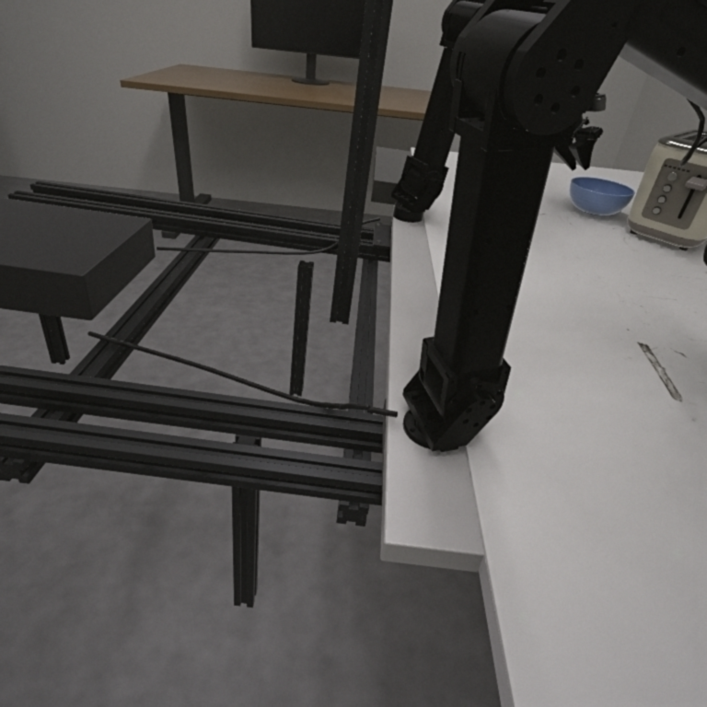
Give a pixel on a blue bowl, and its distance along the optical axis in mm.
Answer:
(600, 194), 1039 mm

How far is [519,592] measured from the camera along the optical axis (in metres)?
0.358

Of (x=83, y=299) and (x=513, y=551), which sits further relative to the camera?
(x=83, y=299)

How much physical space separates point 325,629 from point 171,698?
31.3cm

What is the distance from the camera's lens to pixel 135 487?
130.1cm

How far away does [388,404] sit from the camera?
52.1cm

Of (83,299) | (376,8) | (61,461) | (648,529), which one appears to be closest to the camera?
(648,529)

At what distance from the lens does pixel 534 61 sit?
268 millimetres

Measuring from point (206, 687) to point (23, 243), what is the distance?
0.850m

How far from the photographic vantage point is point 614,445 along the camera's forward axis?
494mm

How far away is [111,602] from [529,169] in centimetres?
116.6

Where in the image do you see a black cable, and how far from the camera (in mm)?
(293, 399), 584 mm

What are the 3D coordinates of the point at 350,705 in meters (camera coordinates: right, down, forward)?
(-0.006, 0.669, 0.940)

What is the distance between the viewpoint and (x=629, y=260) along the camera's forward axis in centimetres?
90.1

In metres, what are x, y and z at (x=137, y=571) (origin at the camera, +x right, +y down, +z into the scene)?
(-0.488, 0.492, 1.117)

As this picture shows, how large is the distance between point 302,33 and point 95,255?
226.9 centimetres

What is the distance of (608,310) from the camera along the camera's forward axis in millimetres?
731

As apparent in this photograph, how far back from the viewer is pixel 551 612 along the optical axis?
0.347 metres

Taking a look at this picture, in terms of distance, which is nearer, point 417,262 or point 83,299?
point 83,299
